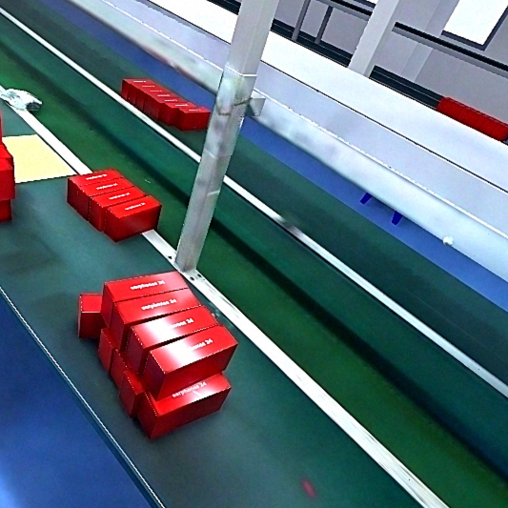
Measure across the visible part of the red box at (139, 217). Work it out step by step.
Actual size ≈ 13.3 cm
Edge pixels: (104, 227), (161, 211)
Size in pixels = sqrt((161 - 104)^2 + (227 - 211)^2) = 59 px
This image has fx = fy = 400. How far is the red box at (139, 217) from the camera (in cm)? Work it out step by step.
Depth = focal length * actual size / size in pixels = 400 * 13.3 / 59 = 90.2 cm
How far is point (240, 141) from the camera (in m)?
1.474
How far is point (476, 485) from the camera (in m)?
0.658
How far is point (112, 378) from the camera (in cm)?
61.6
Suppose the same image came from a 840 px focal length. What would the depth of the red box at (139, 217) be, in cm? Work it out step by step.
Depth = focal length * actual size / size in pixels = 840 * 13.3 / 59 = 189.4 cm
